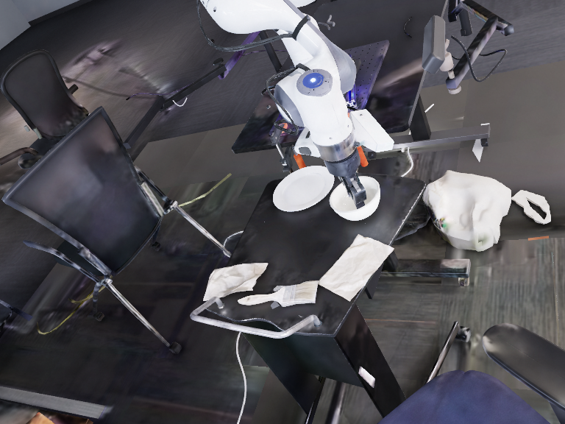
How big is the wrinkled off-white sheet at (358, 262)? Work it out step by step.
Real span ≈ 16.5 cm
Edge pixels: (333, 292), (377, 240)
Span in pixels = √((377 - 333)² + (292 - 240)²) = 68 px
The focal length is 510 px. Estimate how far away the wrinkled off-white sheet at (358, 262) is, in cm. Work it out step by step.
Distance = focal length · real span / span in pixels = 510 · 16.5 / 68 = 123.8 cm
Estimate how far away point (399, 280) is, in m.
2.035
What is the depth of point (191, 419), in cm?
196.8
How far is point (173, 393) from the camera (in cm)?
210.0
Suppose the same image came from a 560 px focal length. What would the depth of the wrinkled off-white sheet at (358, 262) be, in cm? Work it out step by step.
Distance = focal length · real span / span in pixels = 560 · 16.5 / 68 = 135.9 cm
